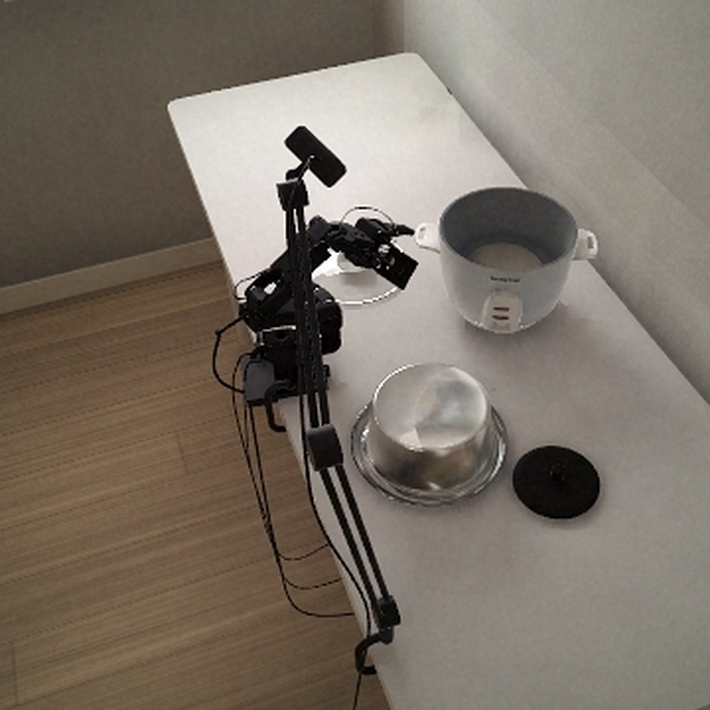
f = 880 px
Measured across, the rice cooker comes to 24 centimeters.
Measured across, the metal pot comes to 21 centimeters.
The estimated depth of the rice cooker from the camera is 150 centimeters.
